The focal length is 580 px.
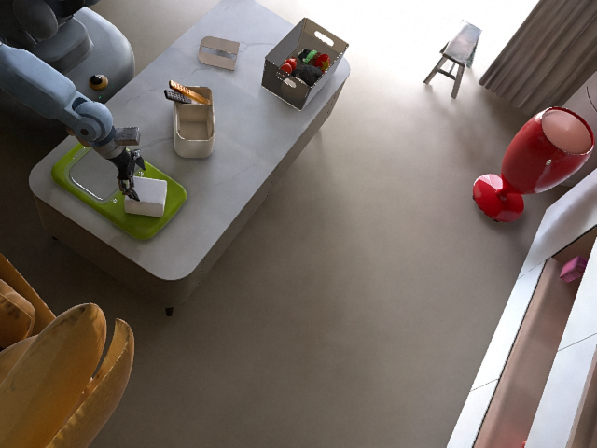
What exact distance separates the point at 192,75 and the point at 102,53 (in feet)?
1.222

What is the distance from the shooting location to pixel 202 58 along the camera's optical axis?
6.918 ft

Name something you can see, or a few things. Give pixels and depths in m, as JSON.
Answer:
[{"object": "smoky grey storage box", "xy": [295, 97], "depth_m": 2.061}, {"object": "slotted plate", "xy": [229, 63], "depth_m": 2.121}, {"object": "orange remote control", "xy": [201, 99], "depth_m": 1.932}, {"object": "beige divided storage box", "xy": [196, 123], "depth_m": 1.972}]

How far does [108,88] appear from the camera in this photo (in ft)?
6.972

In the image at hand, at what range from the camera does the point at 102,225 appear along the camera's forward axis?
172.7 cm

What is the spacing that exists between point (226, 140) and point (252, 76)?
31.4 cm

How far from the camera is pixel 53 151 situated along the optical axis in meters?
1.804

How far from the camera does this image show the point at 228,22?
2234mm

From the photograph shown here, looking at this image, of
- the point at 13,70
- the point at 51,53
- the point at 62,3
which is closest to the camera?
the point at 13,70

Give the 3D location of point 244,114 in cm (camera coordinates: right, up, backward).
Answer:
(-18.8, 38.4, -204.6)

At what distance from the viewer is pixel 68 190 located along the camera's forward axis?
1.732m

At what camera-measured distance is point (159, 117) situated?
195.6 cm

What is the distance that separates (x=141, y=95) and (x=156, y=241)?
55.2cm

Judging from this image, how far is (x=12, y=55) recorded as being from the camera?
1311mm

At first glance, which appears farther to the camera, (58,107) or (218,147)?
(218,147)

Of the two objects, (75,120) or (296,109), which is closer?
(75,120)

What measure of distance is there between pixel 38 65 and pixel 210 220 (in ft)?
2.208

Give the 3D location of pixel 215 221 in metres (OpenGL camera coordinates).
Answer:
(-0.260, 0.007, -1.820)
